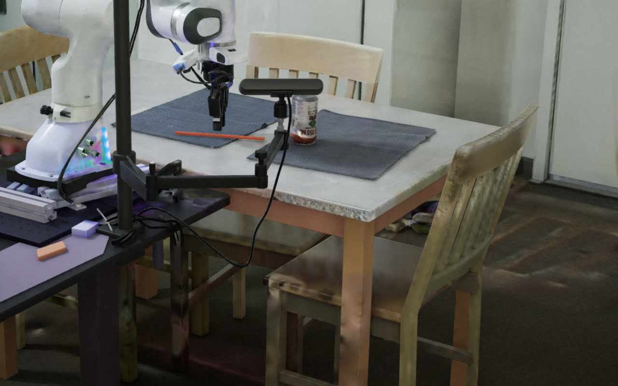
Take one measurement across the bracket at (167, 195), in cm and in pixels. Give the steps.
Real size: about 5.6 cm
Edge pixels: (158, 195), (182, 195)
Size in the image = 182 - 158 = 24 px
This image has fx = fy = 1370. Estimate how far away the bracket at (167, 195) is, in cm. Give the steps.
Depth = focal length * real size / size in the image = 1370 * 5.6 / 24 = 319.7 cm
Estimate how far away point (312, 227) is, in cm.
311.5
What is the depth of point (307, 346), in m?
4.04
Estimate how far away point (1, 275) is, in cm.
264.5
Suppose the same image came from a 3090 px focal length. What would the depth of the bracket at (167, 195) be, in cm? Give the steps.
Depth = focal length * real size / size in the image = 3090 * 5.6 / 24 = 721.0 cm
